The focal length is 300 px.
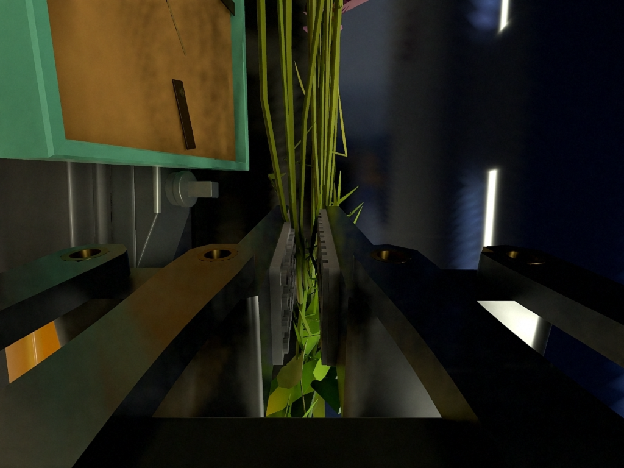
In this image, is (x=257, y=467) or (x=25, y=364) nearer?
(x=257, y=467)

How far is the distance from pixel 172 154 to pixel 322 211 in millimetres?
64

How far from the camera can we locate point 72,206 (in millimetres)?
121

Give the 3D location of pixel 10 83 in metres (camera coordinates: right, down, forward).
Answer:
(-0.069, -0.035, 0.069)

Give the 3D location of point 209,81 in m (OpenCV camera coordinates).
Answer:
(-0.054, -0.080, 0.158)

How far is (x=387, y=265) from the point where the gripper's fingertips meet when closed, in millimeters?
66

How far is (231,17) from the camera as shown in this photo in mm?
180

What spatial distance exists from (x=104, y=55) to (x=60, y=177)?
0.055 metres

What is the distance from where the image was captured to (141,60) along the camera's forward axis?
0.109 metres

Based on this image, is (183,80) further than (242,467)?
Yes

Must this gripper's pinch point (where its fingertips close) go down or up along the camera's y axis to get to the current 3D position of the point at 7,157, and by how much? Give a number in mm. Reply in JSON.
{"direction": "up", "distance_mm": 21}

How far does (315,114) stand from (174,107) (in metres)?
0.070

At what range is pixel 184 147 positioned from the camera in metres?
0.138

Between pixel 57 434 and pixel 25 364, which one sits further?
pixel 25 364

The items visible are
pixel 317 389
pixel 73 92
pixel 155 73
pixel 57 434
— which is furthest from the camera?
pixel 317 389

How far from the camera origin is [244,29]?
0.599 ft

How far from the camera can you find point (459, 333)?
27 mm

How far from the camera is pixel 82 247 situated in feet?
0.160

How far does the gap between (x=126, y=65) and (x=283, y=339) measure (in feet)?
0.346

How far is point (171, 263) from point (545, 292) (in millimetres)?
48

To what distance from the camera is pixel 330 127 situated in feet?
0.296

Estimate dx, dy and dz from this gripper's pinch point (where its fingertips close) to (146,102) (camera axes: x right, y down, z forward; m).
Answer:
(-0.060, -0.051, 0.006)

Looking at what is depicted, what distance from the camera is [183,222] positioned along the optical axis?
16.0 cm

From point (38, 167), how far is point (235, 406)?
134 mm

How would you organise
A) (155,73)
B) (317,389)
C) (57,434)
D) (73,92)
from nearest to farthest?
(57,434), (73,92), (155,73), (317,389)

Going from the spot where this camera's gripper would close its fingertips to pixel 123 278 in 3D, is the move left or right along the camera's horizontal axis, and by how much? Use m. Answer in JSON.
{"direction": "left", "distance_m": 0.028}

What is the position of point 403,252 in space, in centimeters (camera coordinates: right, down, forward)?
(1.4, 0.3, 4.7)
